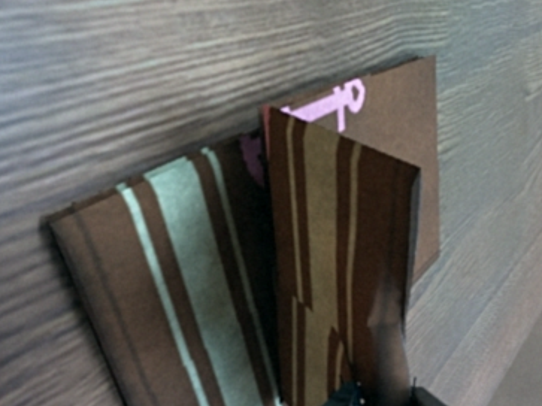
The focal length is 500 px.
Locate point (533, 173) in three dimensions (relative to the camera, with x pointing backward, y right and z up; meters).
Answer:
(-0.575, 0.327, 0.036)

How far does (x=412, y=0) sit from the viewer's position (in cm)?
31.0

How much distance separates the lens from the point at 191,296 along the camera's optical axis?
0.720ft

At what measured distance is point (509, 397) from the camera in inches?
23.83

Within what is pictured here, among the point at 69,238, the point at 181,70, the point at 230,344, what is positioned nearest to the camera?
the point at 69,238

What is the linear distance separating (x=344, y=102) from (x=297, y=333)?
4.39 inches

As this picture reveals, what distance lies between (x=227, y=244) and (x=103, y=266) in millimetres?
54

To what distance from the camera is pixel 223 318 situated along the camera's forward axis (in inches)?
9.23

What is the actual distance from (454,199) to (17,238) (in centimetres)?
33.7

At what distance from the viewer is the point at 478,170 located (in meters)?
0.443

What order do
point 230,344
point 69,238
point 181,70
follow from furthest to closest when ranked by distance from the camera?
point 230,344, point 181,70, point 69,238

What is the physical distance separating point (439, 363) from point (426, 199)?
204 millimetres

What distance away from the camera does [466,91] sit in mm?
393

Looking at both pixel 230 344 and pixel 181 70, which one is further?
pixel 230 344

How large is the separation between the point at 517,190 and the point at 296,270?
429mm

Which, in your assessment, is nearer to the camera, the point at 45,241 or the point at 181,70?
the point at 45,241

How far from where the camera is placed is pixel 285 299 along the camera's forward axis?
230 mm

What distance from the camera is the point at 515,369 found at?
0.645m

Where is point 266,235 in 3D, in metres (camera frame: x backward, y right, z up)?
(-0.243, -0.001, -0.015)

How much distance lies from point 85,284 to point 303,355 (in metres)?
0.096

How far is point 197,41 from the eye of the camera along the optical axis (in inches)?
8.17

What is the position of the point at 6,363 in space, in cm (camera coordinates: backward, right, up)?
(-18.4, -8.3, -5.2)
